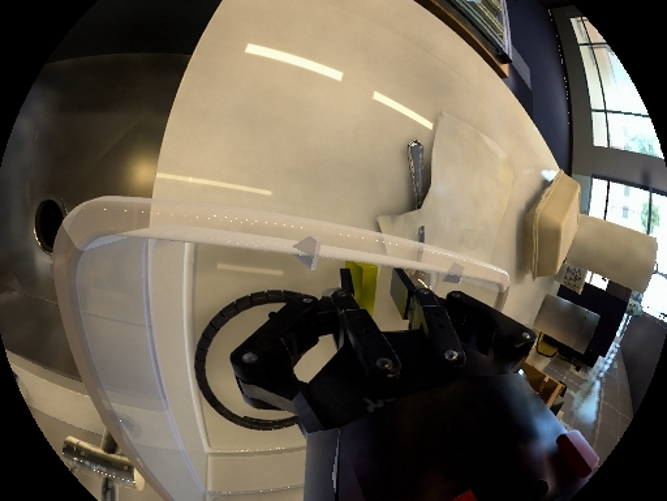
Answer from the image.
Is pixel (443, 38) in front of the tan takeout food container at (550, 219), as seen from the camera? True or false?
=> true
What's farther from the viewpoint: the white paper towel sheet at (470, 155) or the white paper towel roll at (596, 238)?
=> the white paper towel roll
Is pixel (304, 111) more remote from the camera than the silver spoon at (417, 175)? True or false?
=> false
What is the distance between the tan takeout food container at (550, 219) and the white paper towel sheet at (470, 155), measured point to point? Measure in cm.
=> 20.5 centimeters
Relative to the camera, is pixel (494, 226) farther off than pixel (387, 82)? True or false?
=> true
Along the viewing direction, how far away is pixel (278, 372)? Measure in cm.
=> 7.2 centimeters
